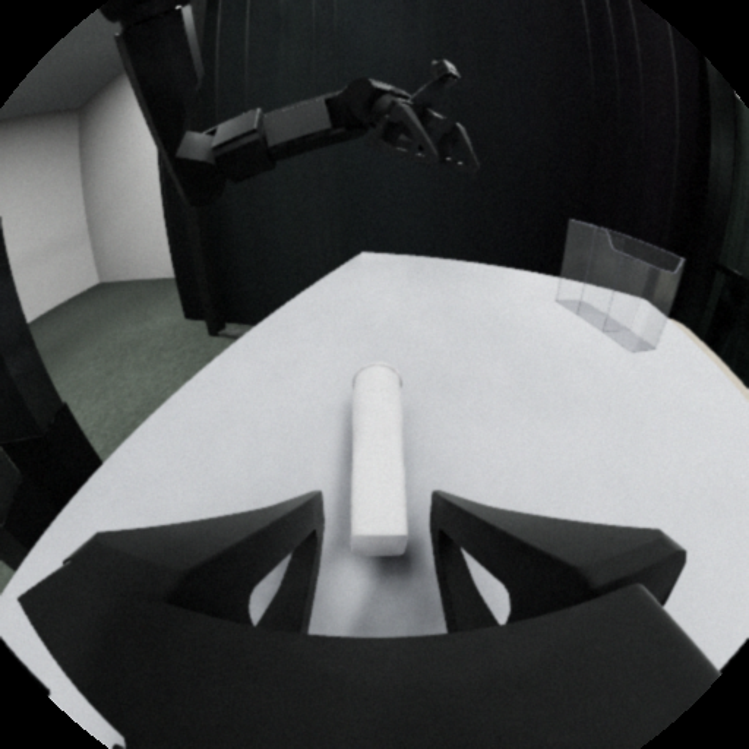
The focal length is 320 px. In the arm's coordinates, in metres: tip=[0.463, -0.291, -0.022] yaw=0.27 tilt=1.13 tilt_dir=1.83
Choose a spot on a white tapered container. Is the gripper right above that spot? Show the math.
White tapered container: pixel (381, 403)
Spot straight below the gripper: (376, 529)
Gap right in the image ≈ 0.003 m
Gap up in the image ≈ 0.047 m
Image right, in the arm's axes = (cos(yaw), sin(yaw)) = (cos(0.27), sin(0.27)) = (0.964, 0.267)
Image up, in the arm's axes = (-sin(yaw), cos(yaw)) = (-0.267, 0.964)
Move = gap right × image right + gap up × image up = 0.003 × (0.964, 0.267) + 0.047 × (-0.267, 0.964) = (-0.010, 0.046) m
New position = tip + move = (0.463, -0.291) + (-0.010, 0.046) = (0.453, -0.245) m
Distance to move = √((-0.010)² + 0.046²) = 0.047 m
Lined up (within 0.02 m)? 0.047 ≥ 0.02, so no
